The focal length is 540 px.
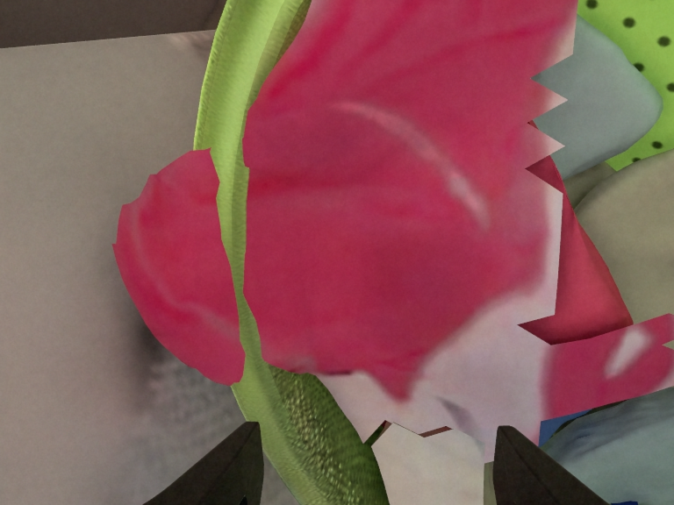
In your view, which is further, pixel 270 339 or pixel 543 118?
pixel 543 118

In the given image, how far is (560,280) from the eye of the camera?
0.226 m

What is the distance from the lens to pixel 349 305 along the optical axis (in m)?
0.233

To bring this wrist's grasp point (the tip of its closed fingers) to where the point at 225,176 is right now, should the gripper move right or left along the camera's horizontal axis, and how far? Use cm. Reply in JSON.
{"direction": "left", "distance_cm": 5.0}

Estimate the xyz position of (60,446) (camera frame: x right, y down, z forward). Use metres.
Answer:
(-0.100, 0.071, 0.195)

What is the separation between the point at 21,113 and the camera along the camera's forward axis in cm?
26.8

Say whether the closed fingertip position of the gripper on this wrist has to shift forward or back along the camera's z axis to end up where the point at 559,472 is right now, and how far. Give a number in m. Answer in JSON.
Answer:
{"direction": "back", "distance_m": 0.027}

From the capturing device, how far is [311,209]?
217mm

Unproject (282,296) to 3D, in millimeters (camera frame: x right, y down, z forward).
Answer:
(-23, 19, 226)

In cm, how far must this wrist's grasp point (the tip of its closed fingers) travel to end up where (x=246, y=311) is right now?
11.8

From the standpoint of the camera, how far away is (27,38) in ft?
1.644

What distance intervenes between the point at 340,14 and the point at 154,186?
0.322 feet

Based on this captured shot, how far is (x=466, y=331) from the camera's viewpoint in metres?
0.234

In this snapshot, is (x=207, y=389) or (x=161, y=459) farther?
(x=207, y=389)

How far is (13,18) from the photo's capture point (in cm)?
46.9

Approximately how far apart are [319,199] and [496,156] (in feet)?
0.235

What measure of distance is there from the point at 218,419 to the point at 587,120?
0.224 metres

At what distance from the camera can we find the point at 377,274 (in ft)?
0.747

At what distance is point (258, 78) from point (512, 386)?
17.3cm

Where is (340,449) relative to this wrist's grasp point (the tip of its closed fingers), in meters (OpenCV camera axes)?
(-0.007, 0.055, 0.150)

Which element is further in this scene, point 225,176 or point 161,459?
point 161,459

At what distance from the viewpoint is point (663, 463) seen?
30.9 cm

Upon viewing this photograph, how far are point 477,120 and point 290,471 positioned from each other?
0.172m

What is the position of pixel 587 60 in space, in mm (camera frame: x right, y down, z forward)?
(112, -86, 240)

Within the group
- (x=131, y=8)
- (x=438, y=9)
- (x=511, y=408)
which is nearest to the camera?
(x=438, y=9)

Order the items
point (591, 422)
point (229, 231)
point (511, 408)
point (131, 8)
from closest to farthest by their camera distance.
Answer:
point (229, 231), point (511, 408), point (591, 422), point (131, 8)

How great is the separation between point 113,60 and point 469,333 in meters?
0.283
